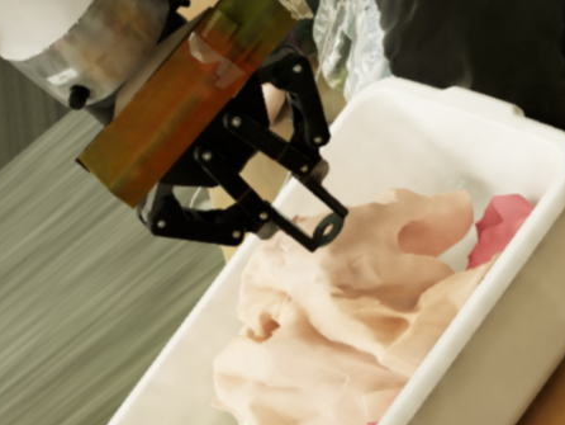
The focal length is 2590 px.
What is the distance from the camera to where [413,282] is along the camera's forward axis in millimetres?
1611

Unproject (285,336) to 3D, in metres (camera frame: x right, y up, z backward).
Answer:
(0.002, -0.077, -1.609)

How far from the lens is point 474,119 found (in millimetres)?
1674

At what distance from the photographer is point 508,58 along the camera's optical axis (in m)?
2.194

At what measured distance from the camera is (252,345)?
1.623m

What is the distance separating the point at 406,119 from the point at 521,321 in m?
0.243

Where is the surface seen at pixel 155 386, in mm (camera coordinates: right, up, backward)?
(-86, -117, -1749)

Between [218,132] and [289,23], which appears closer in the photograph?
[289,23]

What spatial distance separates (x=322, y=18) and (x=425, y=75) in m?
0.292

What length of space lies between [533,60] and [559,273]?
0.614 metres

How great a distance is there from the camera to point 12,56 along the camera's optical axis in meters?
1.387

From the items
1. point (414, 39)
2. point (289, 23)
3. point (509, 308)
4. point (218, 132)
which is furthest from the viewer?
point (414, 39)

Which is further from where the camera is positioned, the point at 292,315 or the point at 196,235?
the point at 292,315

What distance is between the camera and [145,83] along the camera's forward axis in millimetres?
1366

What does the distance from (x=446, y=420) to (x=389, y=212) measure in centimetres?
14.6

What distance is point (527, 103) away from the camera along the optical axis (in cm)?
217.4

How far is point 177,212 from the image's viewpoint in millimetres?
1467

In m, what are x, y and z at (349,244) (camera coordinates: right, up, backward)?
(0.041, -0.020, -1.614)

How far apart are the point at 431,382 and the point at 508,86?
68.2cm

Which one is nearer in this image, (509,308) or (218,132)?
(218,132)

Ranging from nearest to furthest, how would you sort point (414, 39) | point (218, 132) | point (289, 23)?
point (289, 23)
point (218, 132)
point (414, 39)

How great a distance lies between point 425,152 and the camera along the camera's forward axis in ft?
5.897

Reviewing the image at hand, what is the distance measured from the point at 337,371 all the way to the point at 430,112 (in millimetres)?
220
